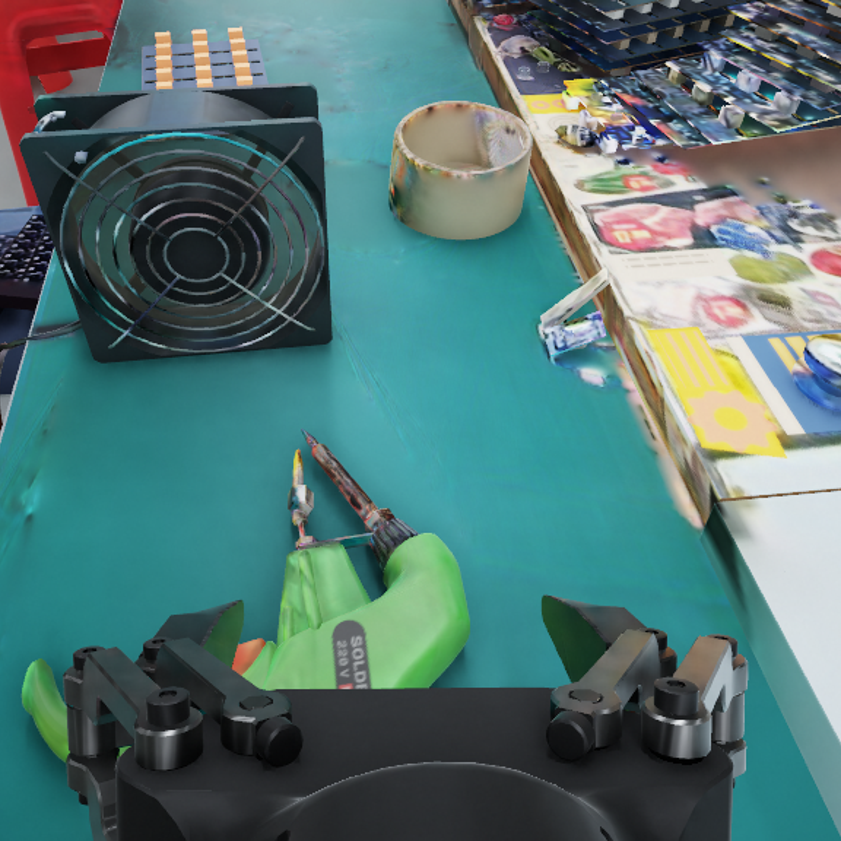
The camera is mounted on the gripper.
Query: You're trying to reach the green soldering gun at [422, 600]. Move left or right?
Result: right
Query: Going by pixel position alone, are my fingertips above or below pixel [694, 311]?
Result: below
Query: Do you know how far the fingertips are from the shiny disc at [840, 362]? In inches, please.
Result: roughly 9.4 in
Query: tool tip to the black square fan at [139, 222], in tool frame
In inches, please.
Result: left 4.1 in, then up 5.2 in, then forward 4.1 in
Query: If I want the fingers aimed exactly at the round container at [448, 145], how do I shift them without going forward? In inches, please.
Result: right 1.9 in, then up 8.6 in
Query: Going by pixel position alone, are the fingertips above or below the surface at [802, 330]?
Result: below
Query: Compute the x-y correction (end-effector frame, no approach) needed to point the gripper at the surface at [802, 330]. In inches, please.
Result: right 8.1 in, then up 3.5 in
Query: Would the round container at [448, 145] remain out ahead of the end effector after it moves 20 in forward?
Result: nope
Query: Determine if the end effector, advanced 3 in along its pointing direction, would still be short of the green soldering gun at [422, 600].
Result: nope
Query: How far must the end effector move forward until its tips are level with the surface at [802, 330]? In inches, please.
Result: roughly 5.6 in
